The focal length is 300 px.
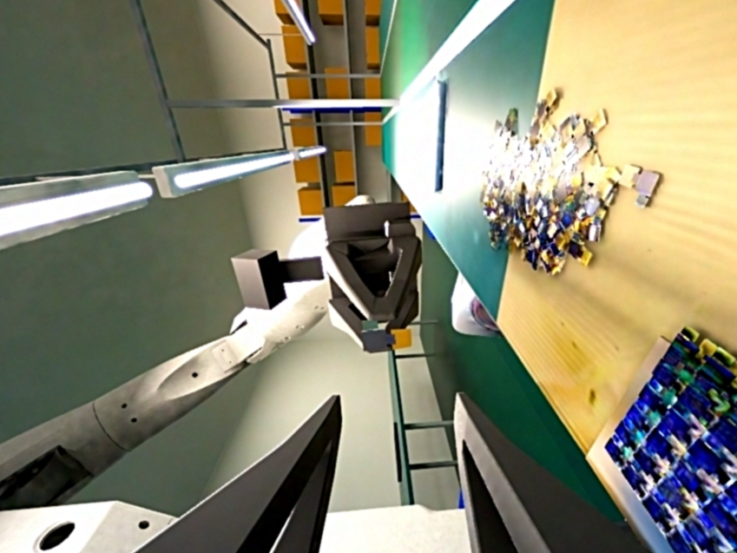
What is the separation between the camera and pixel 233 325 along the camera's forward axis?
651mm

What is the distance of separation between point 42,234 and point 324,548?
569 mm

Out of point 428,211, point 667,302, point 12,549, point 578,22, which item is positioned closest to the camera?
point 667,302

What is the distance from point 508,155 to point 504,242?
0.10 metres

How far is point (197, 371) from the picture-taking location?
63.2 centimetres

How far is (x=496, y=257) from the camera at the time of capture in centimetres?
38.6

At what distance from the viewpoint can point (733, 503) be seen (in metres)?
0.12

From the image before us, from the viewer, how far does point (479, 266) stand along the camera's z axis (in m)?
0.45

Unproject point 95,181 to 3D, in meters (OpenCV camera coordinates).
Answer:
(-0.463, -0.163, 0.573)

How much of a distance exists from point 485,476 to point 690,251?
167 millimetres

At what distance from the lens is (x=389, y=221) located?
21.8 cm

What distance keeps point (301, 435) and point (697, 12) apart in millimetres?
252

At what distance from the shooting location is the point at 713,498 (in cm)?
12.5

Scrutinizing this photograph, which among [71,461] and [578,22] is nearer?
[578,22]

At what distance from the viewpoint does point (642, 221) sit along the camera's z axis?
0.548 feet

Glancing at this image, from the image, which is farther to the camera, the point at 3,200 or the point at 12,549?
the point at 3,200

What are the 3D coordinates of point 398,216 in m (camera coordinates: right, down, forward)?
(0.025, -0.045, 0.230)
